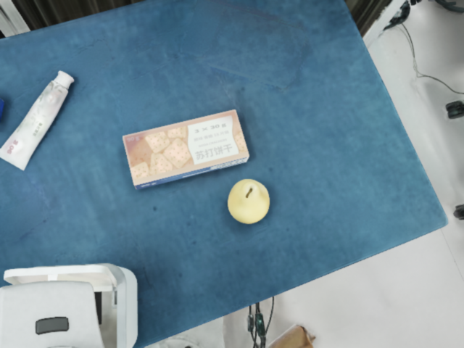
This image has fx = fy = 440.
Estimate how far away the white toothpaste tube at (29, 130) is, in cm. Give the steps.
Real size ~ 16.0 cm
Opposite edges: (10, 163), (57, 82)
Apparent size = sqrt((57 - 10)**2 + (163 - 82)**2) = 94 px
Depth = focal length * real size / apparent size = 440 * 16.0 / 94 = 74.9 cm
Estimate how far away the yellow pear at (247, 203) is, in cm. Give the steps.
Real size ~ 7.3 cm
Opposite edges: (239, 221), (258, 182)
Apparent size = sqrt((258 - 239)**2 + (221 - 182)**2) = 43 px
Depth = focal length * real size / apparent size = 440 * 7.3 / 43 = 74.7 cm
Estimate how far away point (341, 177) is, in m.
0.815
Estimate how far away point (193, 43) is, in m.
0.844
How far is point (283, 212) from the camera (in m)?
0.789
